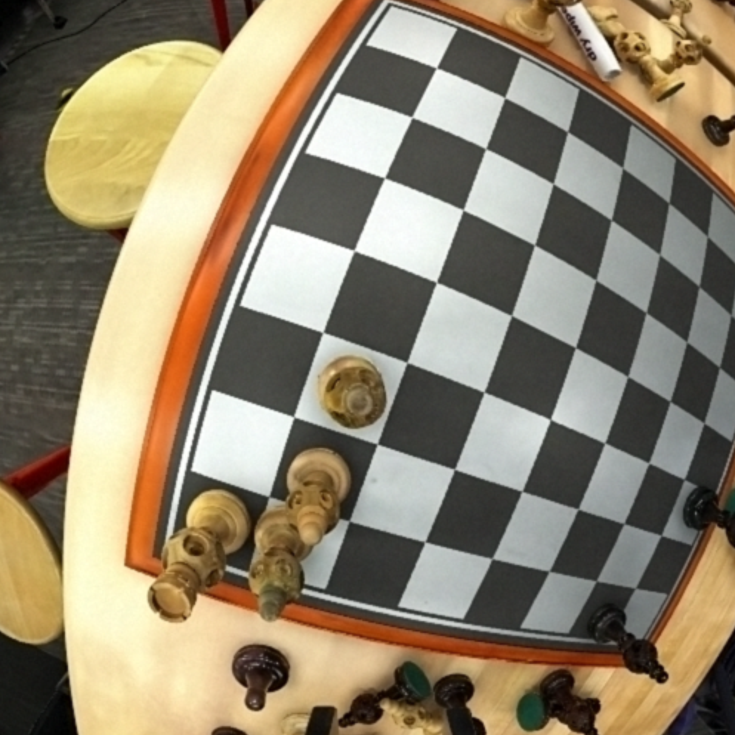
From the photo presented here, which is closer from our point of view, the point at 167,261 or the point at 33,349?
the point at 167,261

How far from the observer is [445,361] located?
189mm

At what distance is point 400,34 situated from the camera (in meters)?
0.184

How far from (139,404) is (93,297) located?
1.212m

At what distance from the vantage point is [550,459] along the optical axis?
0.640 ft

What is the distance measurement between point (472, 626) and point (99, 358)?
0.828ft

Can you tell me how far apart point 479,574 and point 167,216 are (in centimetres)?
25.1

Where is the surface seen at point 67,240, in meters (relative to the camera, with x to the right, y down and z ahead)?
(-0.986, -0.465, 1.105)

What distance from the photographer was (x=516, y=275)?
0.191 m

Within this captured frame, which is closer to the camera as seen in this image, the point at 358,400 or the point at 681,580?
the point at 358,400

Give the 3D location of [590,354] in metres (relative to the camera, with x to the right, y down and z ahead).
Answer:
(0.115, -0.010, 0.196)

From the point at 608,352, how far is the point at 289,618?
0.222 meters

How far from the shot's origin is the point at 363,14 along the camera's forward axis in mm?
181

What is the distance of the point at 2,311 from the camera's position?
1.081 meters

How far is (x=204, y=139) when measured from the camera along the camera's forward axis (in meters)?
0.196

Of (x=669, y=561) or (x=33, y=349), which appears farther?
(x=33, y=349)

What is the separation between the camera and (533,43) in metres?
0.193
